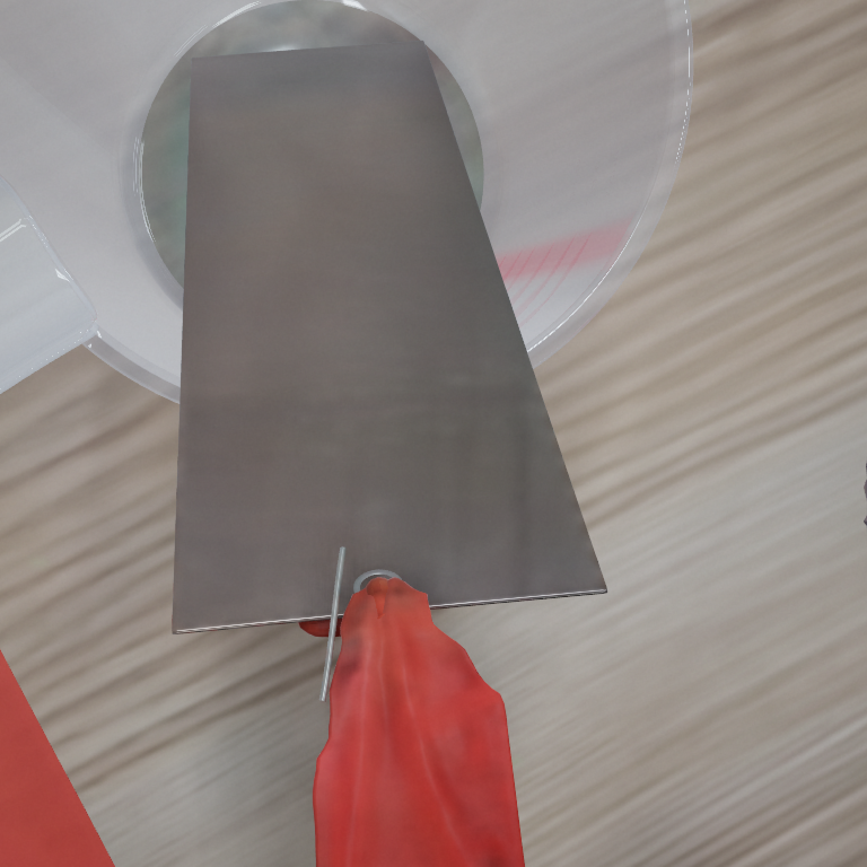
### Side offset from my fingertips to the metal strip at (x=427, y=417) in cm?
0.5 centimetres to the right

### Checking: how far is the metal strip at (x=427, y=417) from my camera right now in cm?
16.3 centimetres

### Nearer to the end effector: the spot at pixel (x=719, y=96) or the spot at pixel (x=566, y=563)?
the spot at pixel (x=566, y=563)

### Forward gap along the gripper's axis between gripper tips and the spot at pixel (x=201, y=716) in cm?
8.3 centimetres

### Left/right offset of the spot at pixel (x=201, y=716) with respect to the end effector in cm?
3.1 centimetres to the left

